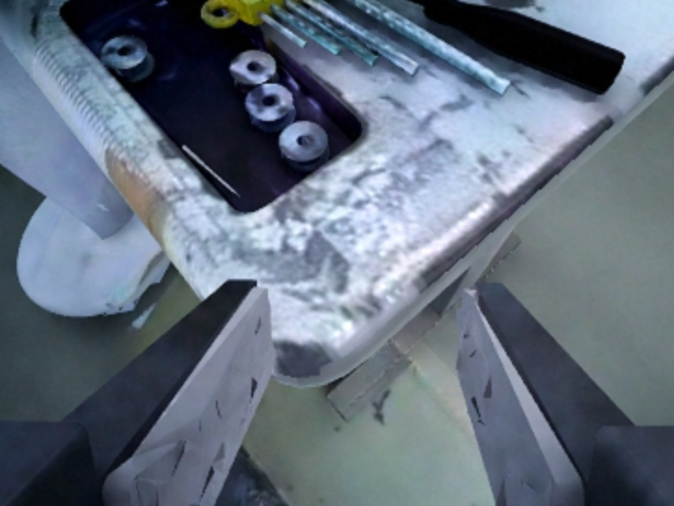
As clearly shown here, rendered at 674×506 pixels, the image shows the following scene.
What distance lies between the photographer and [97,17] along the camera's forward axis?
246mm

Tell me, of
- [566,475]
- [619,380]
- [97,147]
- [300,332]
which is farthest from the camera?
[619,380]

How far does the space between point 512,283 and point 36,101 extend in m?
0.908

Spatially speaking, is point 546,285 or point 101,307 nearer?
point 101,307

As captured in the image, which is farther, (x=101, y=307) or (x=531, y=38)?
(x=101, y=307)

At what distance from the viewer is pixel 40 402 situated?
3.123 ft

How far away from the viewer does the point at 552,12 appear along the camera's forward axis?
0.216 metres

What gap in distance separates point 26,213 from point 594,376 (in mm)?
1352

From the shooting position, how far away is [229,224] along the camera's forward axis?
0.179 meters

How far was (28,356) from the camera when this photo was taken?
991 mm

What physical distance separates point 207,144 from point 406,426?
2.634 feet

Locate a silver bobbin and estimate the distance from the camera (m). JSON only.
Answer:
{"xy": [129, 53], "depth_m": 0.224}

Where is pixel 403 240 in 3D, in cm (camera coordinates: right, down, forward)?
(2.7, -0.5, 17.1)

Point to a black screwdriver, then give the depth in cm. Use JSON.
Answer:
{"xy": [570, 53], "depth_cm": 18.3}

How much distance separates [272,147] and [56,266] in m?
0.875

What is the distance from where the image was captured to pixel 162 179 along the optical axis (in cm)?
19.0

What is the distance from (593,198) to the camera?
3.437 feet

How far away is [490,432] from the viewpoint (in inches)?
1.86

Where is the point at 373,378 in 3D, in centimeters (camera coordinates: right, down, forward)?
(7.6, 25.5, 88.6)
